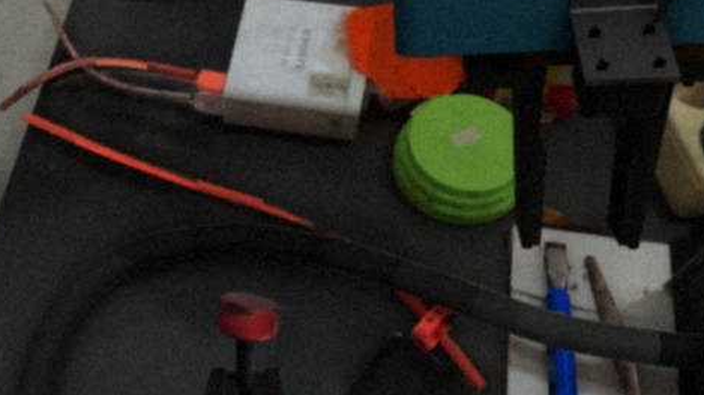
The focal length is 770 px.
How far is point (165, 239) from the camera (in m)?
0.438
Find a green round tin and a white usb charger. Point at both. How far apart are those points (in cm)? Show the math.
Green round tin: pixel (436, 208), depth ≈ 45.4 cm
White usb charger: pixel (285, 90), depth ≈ 47.6 cm
Offset in the image plane ≈ 11.4 cm
Depth offset = 47.6 − 45.4 = 2.2 cm
Total distance = √(offset in the image plane² + depth offset²) = √(11.4² + 2.2²) = 11.6 cm
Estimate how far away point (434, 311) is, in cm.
42.5
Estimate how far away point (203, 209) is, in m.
0.468
